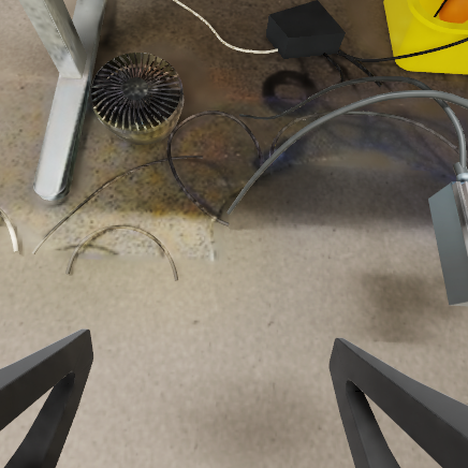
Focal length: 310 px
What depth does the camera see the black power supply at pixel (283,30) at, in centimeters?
79.8 cm

